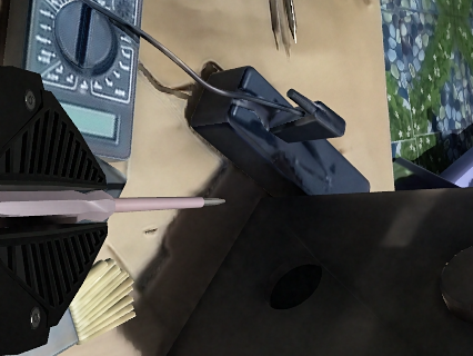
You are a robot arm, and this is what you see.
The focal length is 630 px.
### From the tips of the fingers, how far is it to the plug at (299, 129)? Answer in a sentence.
Measured at the fingertips, my distance to the plug at (299, 129) is 23.5 centimetres.

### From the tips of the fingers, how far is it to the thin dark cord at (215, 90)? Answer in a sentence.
Measured at the fingertips, my distance to the thin dark cord at (215, 90) is 19.0 centimetres.

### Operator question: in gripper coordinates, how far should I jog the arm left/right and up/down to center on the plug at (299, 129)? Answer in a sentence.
In the gripper's own frame, pointing the fingers straight at the plug at (299, 129) calls for a shift of 6.0 centimetres to the right and 4.8 centimetres up.

